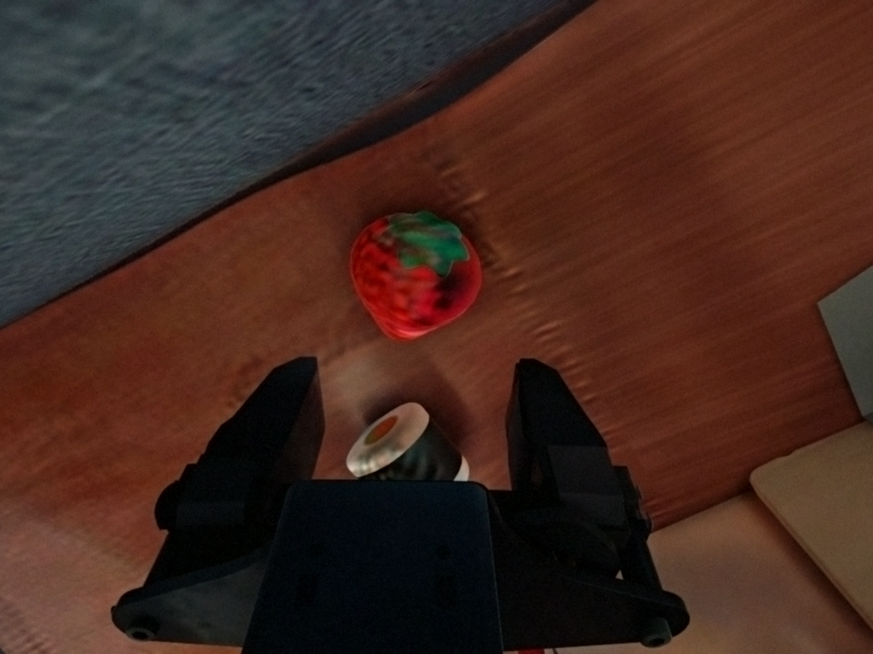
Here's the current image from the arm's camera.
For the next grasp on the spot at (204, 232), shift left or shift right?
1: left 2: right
1
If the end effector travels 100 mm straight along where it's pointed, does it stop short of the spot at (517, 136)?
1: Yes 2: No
2
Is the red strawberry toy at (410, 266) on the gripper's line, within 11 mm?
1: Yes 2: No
2
